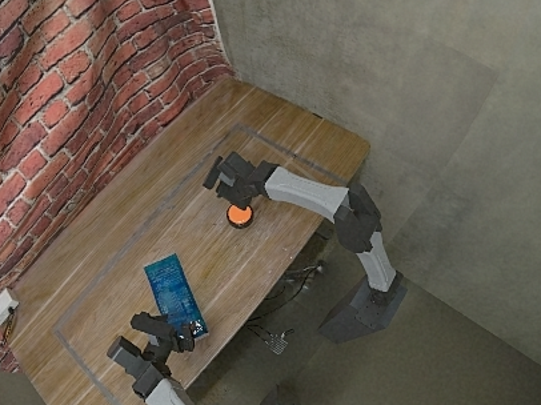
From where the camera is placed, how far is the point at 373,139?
3.884ft

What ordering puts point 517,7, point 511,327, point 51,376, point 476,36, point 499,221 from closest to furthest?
point 517,7 < point 476,36 < point 51,376 < point 499,221 < point 511,327

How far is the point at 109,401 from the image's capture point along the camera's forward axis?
78.3 cm

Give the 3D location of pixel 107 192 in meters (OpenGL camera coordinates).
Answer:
(-0.621, 0.033, -1.132)

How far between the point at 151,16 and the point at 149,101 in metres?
0.342

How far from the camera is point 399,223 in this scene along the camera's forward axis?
147.6 centimetres

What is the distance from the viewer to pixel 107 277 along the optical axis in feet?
3.200

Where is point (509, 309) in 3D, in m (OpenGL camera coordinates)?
(1.272, -0.571, -1.340)

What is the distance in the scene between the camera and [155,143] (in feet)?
4.050

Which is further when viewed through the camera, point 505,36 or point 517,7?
point 505,36

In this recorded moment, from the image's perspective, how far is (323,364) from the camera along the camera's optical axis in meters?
1.613

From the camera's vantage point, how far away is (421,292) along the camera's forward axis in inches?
69.79

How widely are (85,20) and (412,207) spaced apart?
1397mm

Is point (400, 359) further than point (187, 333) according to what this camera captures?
Yes

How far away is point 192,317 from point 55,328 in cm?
50.4

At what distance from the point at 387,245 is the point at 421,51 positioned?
1.136 meters

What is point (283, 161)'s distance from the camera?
1173mm
